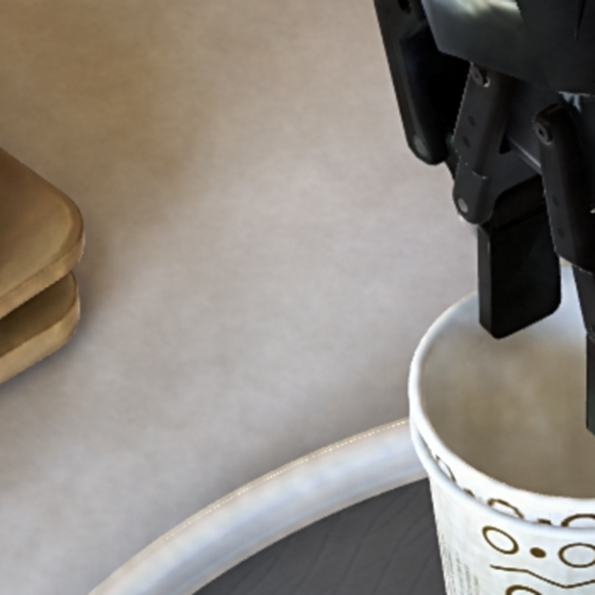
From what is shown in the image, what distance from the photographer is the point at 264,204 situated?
1504 mm

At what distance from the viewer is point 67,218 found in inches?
57.27

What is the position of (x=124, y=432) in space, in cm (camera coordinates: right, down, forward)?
(-5.1, 4.0, 143.6)

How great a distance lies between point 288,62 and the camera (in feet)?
5.091

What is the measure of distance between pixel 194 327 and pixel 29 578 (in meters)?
0.111

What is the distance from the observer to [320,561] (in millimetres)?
1364

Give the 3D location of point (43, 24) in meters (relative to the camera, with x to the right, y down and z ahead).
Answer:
(-0.082, -0.088, 1.569)

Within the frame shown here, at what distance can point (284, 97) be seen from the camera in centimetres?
154.0

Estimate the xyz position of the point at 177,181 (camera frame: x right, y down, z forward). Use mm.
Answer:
(-37, -36, 1513)

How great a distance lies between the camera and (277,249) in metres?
1.490

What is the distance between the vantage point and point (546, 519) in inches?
47.90

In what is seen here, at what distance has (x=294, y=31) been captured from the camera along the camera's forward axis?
1.562m

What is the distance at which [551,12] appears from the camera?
1103 millimetres

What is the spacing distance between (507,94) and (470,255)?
0.323 metres
